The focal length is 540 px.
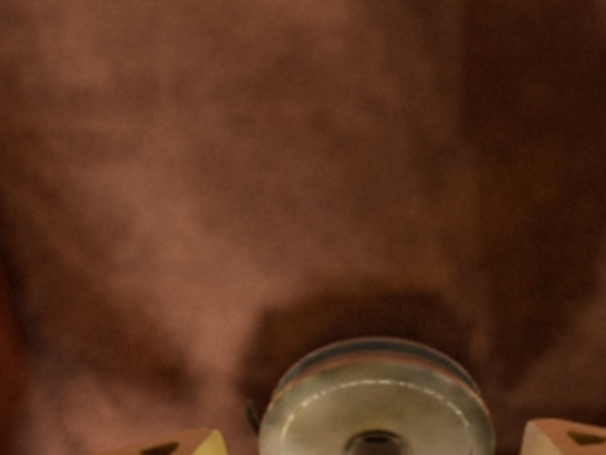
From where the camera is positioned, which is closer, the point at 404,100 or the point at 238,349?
the point at 404,100

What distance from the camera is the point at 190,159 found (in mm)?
82

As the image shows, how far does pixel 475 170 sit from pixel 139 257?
0.185 feet

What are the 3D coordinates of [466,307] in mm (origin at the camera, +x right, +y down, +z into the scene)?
(27, 13, 86)

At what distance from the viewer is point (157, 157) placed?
8.2 cm

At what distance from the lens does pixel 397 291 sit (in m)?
0.086

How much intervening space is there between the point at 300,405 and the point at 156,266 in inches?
1.33

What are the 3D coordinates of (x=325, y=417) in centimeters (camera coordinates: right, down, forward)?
(0.3, 3.2, 8.8)

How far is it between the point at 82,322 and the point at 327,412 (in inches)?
1.94

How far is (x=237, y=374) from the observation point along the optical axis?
0.097m

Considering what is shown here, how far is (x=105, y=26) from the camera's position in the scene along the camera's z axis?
0.075 metres

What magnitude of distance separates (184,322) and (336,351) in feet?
0.090

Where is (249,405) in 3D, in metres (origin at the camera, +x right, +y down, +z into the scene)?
(-0.010, 0.032, 0.095)

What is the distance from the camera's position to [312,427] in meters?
0.089

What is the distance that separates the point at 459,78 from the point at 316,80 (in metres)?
0.020

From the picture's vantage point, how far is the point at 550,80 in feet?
0.230

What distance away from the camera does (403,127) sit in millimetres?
76

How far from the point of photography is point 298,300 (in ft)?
0.292

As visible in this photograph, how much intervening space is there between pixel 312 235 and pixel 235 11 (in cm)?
3.6
